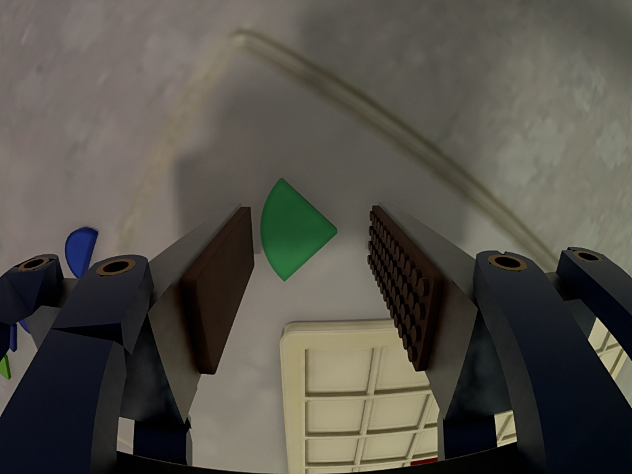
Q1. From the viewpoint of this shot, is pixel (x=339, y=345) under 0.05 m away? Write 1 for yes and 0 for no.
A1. 0

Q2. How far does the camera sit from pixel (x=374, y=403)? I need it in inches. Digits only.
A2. 5.2

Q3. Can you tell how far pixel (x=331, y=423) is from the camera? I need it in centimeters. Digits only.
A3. 13.5

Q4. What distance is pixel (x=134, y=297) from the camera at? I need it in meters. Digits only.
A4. 0.032

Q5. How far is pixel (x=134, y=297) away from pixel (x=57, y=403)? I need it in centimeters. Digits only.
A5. 1.7

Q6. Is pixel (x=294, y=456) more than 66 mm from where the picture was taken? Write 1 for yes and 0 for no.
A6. 1

